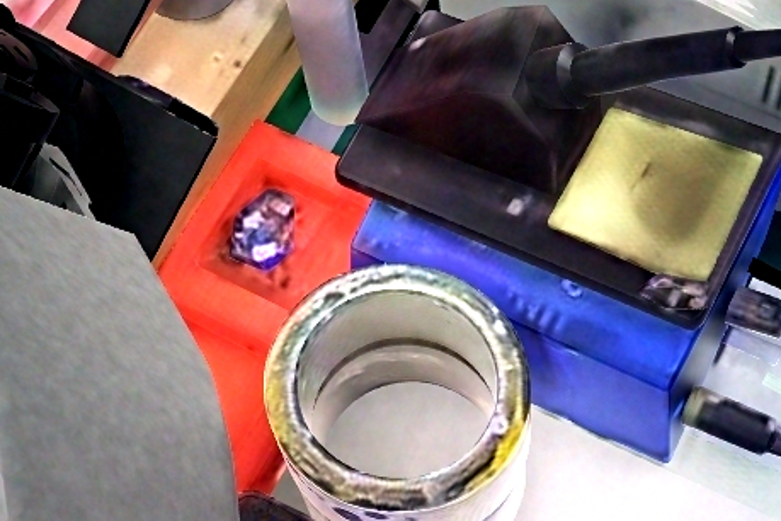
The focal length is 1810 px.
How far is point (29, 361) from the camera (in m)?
0.42
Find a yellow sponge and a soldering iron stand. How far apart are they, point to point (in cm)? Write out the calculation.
Yellow sponge: pixel (647, 203), depth: about 69.7 cm
Soldering iron stand: pixel (450, 167), depth: about 71.2 cm
Gap in the image plane: about 7.7 cm
Depth gap = 71.2 - 69.7 = 1.5 cm
Distance = sqrt(gap in the image plane^2 + depth gap^2) = sqrt(7.7^2 + 1.5^2) = 7.8 cm
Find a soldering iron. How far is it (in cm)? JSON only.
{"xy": [623, 65], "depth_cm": 62.4}
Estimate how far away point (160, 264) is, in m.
0.78
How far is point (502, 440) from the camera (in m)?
0.66
